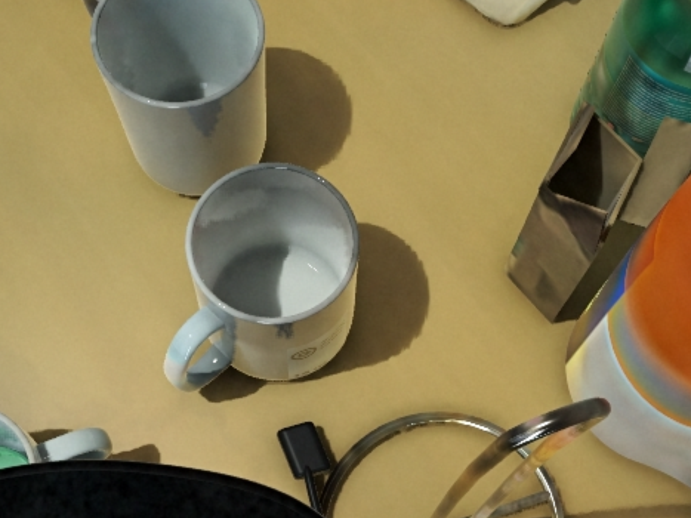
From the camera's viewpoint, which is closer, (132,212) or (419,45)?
(132,212)

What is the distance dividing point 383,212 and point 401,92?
0.278 ft

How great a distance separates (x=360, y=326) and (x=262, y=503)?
359mm

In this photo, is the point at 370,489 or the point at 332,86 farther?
the point at 332,86

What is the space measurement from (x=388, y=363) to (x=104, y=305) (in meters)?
0.169

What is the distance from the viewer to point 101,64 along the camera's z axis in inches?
21.38

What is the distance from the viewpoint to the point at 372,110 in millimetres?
681

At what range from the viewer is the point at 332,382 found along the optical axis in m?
0.615

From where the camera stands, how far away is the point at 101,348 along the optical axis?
2.028ft

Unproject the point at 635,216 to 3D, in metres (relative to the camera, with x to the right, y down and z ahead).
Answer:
(0.142, -0.021, 0.522)

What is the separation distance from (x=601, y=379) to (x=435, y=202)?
163mm

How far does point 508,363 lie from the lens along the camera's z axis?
2.043 ft

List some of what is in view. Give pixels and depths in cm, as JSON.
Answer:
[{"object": "small cardboard box", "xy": [548, 240], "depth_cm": 56.3}, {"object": "tall white mug", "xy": [172, 68], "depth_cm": 65.2}]

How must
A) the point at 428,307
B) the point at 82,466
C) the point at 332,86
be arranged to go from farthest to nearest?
the point at 332,86, the point at 428,307, the point at 82,466

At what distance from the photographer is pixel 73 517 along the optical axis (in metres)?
0.272

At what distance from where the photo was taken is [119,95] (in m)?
0.547

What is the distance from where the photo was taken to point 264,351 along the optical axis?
55.4cm

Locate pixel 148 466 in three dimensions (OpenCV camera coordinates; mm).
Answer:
(-50, 53, 276)
